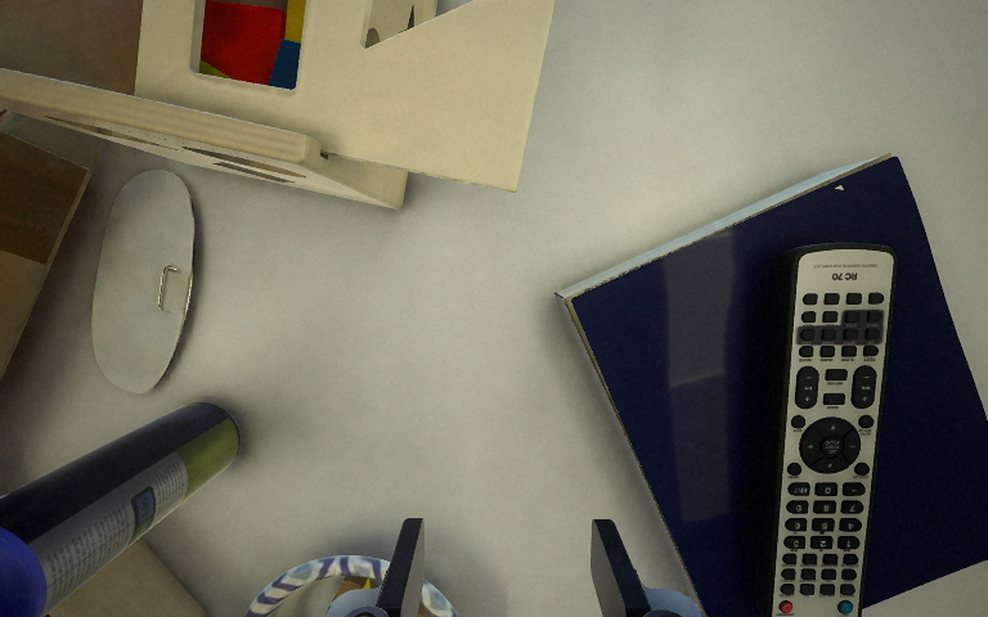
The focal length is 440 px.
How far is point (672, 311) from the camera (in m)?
0.237
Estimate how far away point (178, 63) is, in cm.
14.7
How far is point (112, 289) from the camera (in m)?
0.287
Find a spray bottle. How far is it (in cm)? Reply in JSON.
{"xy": [55, 558], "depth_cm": 17.1}
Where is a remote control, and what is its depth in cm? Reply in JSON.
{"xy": [841, 456], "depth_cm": 22.3}
